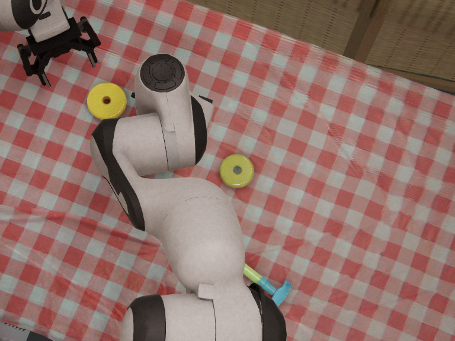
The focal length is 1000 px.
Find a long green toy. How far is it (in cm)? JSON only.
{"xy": [278, 298], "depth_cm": 185.7}
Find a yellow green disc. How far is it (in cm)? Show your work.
Position in the image: (249, 169)
Edges: (219, 171), (254, 171)
Apparent size = 254 - 219 = 35 px
Physical size ≈ 6.6 cm
Depth = focal length · physical size / apparent size = 1000 · 6.6 / 35 = 188.6 cm
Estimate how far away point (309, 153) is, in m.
1.95
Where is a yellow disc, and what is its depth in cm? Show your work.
Position in the image: (104, 89)
Edges: (87, 100), (126, 100)
Apparent size = 126 - 87 = 39 px
Physical size ≈ 7.6 cm
Depth = focal length · physical size / apparent size = 1000 · 7.6 / 39 = 194.9 cm
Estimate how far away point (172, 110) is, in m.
1.54
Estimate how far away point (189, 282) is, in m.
1.29
